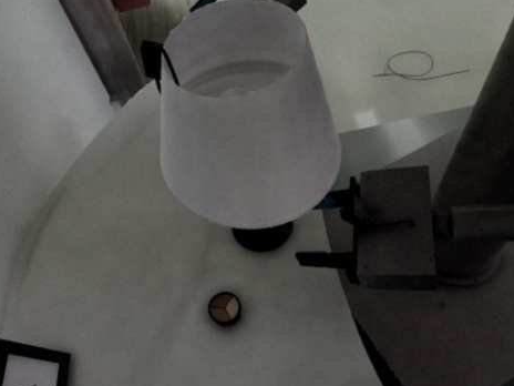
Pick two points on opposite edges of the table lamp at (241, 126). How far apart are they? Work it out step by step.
Actual span ≈ 19.4 cm
Edges: (160, 151), (327, 100)
Apparent span = sqrt((327 - 160)^2 + (151 - 100)^2) = 175 px
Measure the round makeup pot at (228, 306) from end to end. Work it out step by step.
Actual span ≈ 5.2 cm
Edges: (225, 291), (225, 327)
Apparent span = 327 - 291 = 36 px
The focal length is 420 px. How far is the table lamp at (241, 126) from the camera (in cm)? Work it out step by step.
Depth = focal length * actual span / apparent span = 420 * 19.4 / 175 = 46.6 cm
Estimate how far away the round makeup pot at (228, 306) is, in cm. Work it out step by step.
Depth = focal length * actual span / apparent span = 420 * 5.2 / 36 = 60.7 cm
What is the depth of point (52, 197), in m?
0.830
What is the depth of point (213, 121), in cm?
38.8
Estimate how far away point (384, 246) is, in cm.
49.7
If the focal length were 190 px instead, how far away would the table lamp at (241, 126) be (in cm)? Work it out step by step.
Depth = focal length * actual span / apparent span = 190 * 19.4 / 175 = 21.1 cm
